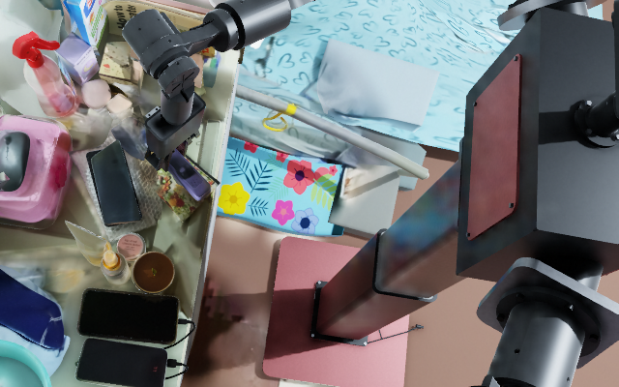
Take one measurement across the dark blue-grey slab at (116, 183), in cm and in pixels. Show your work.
Actual span ~ 6.1 cm
Endpoints: (96, 189), (130, 180)
Apparent span = sqrt((130 - 96)**2 + (189 - 180)**2) = 35 px
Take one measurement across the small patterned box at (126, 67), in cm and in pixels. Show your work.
Actual span ~ 7.9 cm
Endpoints: (101, 61), (142, 71)
Apparent span = sqrt((142 - 101)**2 + (71 - 61)**2) = 42 px
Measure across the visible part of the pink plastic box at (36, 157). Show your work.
Actual span ~ 20.0 cm
Endpoints: (36, 116), (36, 229)
Apparent span = 229 - 116 = 113 px
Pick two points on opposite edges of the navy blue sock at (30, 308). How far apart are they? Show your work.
Actual span ~ 7.5 cm
Endpoints: (16, 332), (39, 294)
Apparent span = sqrt((39 - 16)**2 + (332 - 294)**2) = 44 px
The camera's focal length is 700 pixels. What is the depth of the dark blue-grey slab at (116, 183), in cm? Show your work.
Distance = focal length * actual span / apparent span = 700 * 6.1 / 35 = 122.0 cm
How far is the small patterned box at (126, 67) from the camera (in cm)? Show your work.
Distance = focal length * actual span / apparent span = 700 * 7.9 / 42 = 131.7 cm
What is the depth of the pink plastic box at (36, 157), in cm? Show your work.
Distance = focal length * actual span / apparent span = 700 * 20.0 / 113 = 123.9 cm
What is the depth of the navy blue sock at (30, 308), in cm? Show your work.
Distance = focal length * actual span / apparent span = 700 * 7.5 / 44 = 119.3 cm
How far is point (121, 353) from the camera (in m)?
1.193
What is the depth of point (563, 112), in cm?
89.1
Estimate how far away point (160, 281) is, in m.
1.207
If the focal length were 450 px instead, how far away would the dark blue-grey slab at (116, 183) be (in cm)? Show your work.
Distance = focal length * actual span / apparent span = 450 * 6.1 / 35 = 78.4 cm
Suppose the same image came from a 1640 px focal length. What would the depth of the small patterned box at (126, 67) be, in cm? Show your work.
Distance = focal length * actual span / apparent span = 1640 * 7.9 / 42 = 308.5 cm
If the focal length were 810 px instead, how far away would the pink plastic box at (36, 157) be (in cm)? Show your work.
Distance = focal length * actual span / apparent span = 810 * 20.0 / 113 = 143.4 cm
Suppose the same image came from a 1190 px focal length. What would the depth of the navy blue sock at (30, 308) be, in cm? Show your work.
Distance = focal length * actual span / apparent span = 1190 * 7.5 / 44 = 202.8 cm
